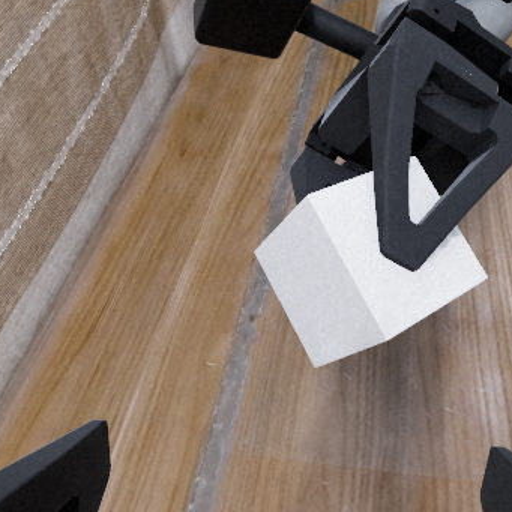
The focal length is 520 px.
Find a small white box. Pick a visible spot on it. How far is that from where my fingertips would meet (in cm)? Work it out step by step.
Where the fingertips would meet: at (297, 456), depth ≈ 11.1 cm
Small white box: at (319, 265), depth ≈ 17.7 cm
Ahead = object depth - fingertip depth = 17.7 - 11.1 = 6.6 cm
Right of the fingertips ≈ 0.6 cm
Down from the fingertips ≈ -3.8 cm
Straight-line distance = √(ahead² + right² + down²) = √(6.6² + 0.6² + (-3.8)²) = 7.6 cm
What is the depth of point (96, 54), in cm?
71.9
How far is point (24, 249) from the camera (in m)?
0.58
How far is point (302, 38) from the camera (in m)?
0.85
